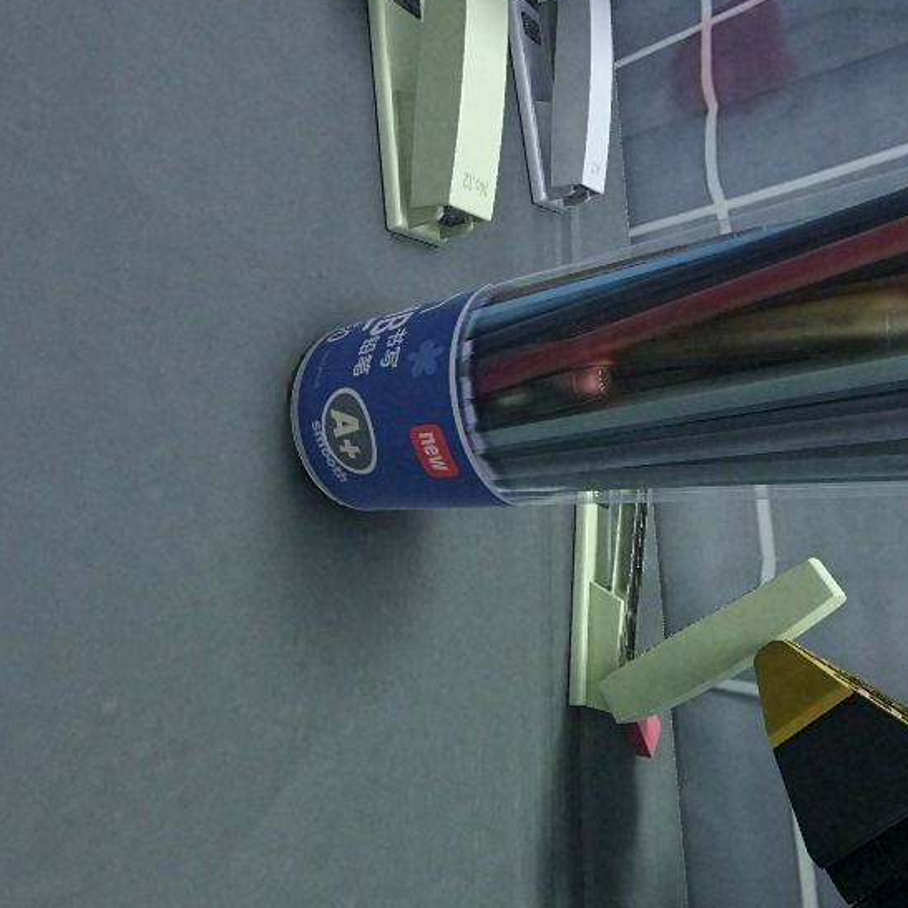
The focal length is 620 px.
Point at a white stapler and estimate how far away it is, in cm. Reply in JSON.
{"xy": [581, 12], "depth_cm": 31.9}
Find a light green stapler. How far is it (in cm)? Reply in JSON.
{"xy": [784, 606], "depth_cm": 25.5}
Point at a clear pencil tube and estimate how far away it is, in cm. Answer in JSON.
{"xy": [712, 336], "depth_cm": 11.2}
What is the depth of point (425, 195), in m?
0.23
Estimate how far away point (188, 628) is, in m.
0.15
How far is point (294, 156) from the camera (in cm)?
20.5
